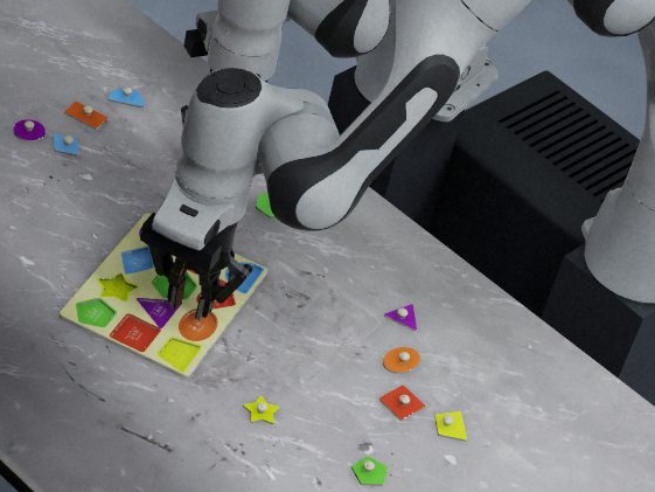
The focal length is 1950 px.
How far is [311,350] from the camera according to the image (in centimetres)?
240.4

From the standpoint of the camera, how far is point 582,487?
232.3 cm

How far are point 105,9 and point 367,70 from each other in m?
0.391

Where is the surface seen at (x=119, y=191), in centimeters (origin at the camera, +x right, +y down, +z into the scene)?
(-27.2, -7.2, 254.8)

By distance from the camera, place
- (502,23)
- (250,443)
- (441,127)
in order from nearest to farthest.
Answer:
(502,23) < (250,443) < (441,127)

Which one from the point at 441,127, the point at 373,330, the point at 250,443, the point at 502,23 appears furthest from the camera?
the point at 441,127

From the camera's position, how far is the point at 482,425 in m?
2.366

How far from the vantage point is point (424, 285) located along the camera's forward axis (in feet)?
8.286

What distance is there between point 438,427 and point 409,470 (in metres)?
0.080

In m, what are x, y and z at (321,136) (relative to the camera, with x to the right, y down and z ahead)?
(-0.006, -0.122, 2.166)

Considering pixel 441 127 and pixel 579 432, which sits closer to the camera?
pixel 579 432

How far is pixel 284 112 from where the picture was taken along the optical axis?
2.183 meters

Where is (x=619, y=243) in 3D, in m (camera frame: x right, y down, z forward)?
(0.381, -0.003, 2.557)

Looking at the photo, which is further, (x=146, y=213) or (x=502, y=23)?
(x=146, y=213)

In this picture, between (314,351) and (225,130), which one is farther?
(314,351)

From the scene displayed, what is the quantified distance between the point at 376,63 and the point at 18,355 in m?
0.736

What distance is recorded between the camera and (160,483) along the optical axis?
7.245 ft

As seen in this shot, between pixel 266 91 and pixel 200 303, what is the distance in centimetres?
31.8

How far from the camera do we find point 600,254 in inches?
101.91

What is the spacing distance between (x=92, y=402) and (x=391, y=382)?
37.1 cm

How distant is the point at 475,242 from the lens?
2.948 metres

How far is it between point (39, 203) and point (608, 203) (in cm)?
74.8

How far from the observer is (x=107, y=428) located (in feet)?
7.389
